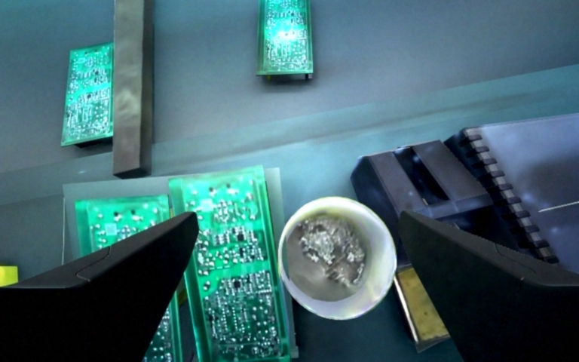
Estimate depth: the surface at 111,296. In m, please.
0.062 metres
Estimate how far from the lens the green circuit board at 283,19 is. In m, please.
0.397 metres
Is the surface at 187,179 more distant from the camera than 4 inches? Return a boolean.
true
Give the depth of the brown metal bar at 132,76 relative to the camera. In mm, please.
365 millimetres
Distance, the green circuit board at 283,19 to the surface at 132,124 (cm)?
27.8 centimetres
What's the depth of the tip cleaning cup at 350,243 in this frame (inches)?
10.7 inches
